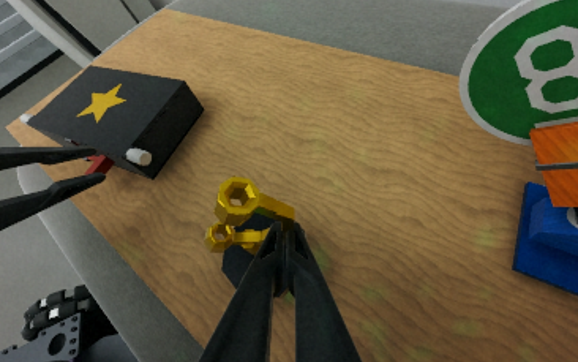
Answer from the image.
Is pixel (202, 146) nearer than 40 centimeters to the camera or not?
Yes
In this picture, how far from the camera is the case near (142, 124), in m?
About 0.201 meters
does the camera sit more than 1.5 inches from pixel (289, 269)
Yes
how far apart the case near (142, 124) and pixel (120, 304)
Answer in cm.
About 16.3 centimeters
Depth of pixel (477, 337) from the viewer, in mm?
About 128 millimeters
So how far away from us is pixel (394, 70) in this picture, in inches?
About 8.8 inches
